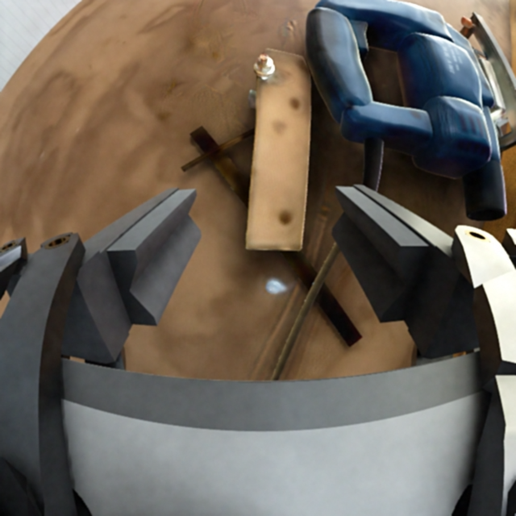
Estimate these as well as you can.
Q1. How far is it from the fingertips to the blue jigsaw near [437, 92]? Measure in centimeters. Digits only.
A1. 14.3

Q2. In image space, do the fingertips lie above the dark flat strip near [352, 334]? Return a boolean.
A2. True

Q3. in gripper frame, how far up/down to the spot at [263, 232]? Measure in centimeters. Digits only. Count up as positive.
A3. -2.5

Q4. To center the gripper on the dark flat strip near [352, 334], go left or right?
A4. right

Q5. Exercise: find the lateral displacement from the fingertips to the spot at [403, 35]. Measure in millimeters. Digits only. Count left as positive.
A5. -113

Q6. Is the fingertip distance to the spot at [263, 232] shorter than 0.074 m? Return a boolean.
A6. True

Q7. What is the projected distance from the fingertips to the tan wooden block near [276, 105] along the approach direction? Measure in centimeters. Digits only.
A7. 7.0

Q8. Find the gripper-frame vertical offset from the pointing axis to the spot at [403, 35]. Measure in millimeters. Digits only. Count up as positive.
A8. 130

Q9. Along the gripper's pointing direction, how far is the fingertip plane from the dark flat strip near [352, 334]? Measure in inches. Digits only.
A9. 0.7

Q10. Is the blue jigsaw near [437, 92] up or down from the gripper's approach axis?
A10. up

